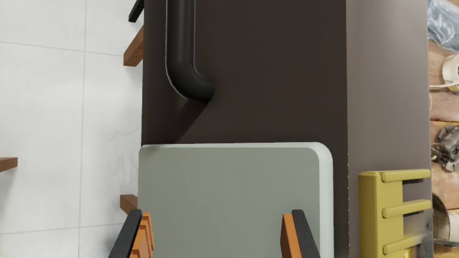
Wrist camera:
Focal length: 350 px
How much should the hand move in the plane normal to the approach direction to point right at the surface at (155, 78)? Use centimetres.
5.7 centimetres left, then 1.3 centimetres down

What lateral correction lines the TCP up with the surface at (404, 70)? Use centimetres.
8.4 centimetres right

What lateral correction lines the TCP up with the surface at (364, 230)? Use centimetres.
5.8 centimetres right

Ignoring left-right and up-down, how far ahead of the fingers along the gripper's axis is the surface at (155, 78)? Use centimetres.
18.3 centimetres

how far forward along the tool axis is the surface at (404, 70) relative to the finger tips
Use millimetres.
60 millimetres

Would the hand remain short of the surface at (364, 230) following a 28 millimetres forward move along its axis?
no

